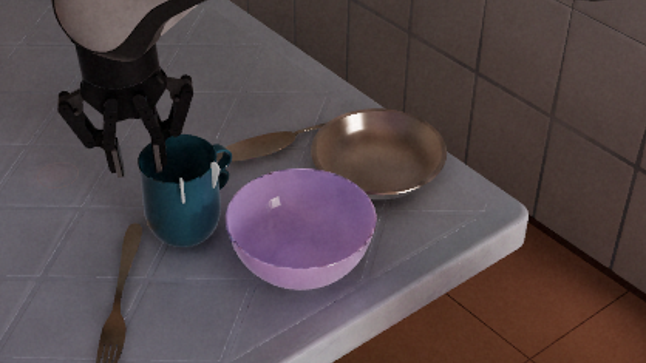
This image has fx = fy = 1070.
the purple bowl est. width: 151mm
the dark teal mug depth: 1157mm
the metal fork depth (from camera): 1156mm
